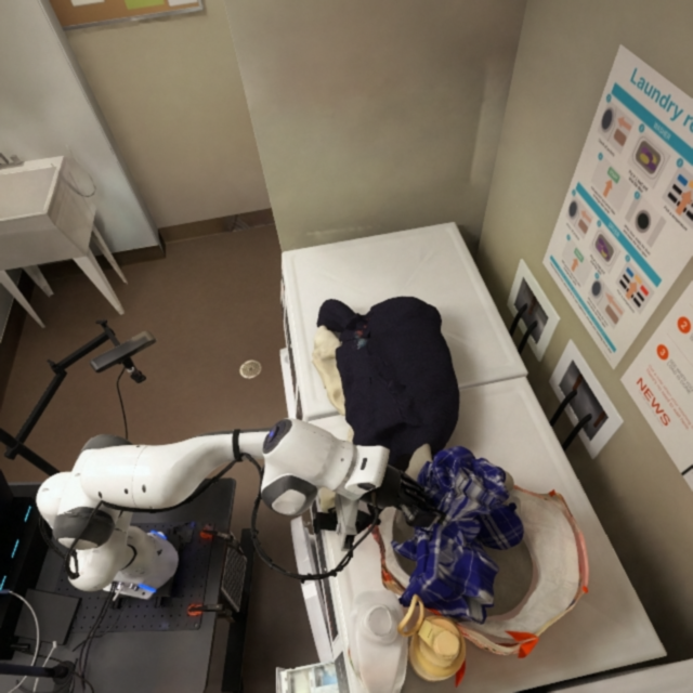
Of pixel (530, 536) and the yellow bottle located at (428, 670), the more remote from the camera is pixel (530, 536).
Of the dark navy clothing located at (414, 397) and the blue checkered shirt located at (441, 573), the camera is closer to the blue checkered shirt.
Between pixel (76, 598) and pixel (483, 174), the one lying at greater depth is pixel (483, 174).
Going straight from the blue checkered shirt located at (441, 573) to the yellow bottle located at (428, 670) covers 0.16 meters.
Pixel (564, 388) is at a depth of 1.52 meters.
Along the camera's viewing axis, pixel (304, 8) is 1.26 meters out.
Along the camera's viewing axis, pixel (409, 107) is 1.48 meters out.
